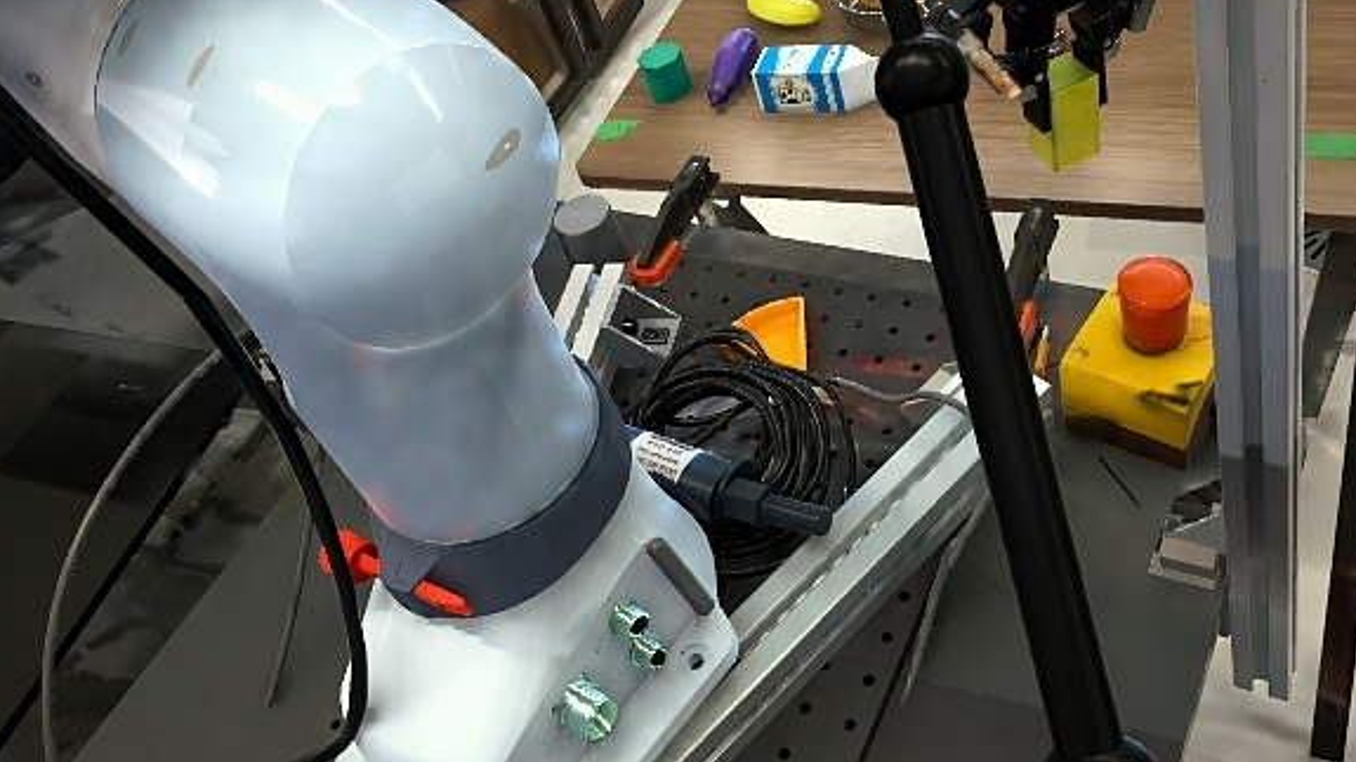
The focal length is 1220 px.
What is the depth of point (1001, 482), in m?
0.345
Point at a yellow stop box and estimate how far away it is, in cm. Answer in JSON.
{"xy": [1170, 406], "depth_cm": 64.5}
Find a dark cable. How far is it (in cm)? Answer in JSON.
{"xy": [694, 340], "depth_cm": 75.9}
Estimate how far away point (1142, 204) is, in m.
0.855
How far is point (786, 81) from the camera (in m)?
1.015
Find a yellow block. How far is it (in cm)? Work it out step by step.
Position in the image: (1078, 130)
Endpoints: (1061, 54), (1065, 169)
Size in pixels = √((1065 - 1061)² + (169 - 54)²) = 115 px
True size ≈ 6.7 cm
Distance from the camera = focal length · true size / size in pixels = 1220 · 6.7 / 115 = 71.1 cm
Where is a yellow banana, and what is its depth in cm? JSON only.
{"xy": [798, 15], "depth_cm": 110.9}
